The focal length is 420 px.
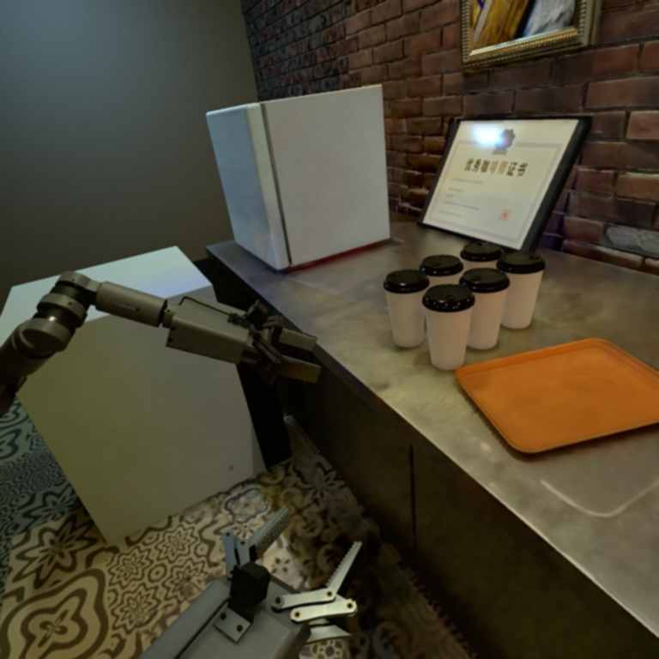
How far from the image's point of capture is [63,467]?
128.5cm

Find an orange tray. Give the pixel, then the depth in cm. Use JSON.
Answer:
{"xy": [535, 388], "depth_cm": 71.6}

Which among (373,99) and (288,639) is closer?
(288,639)

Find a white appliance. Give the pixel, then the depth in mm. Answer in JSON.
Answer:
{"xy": [331, 181], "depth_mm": 1318}

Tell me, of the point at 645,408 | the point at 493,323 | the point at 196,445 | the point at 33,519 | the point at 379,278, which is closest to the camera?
the point at 645,408

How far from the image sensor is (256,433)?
1594mm

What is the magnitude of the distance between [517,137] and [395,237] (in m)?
0.488

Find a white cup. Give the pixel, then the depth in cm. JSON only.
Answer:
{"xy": [453, 329], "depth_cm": 74.3}

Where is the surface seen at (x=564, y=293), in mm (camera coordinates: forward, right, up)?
(1008, 557, 87)

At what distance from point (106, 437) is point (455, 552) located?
1.052m

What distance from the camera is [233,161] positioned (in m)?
1.358

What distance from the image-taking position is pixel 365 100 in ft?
4.173

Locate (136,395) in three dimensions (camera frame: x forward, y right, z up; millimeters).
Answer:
(1310, -597, -203)

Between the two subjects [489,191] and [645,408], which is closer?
[645,408]

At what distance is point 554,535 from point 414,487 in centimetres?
51.1

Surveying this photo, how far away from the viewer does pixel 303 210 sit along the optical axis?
1.309 meters

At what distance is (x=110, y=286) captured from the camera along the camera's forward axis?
535 millimetres

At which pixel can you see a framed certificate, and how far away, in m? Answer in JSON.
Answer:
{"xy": [515, 205], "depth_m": 1.279}

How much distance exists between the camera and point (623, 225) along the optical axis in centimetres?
114.0

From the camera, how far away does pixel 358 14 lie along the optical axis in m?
1.864

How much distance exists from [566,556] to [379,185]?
1191 mm
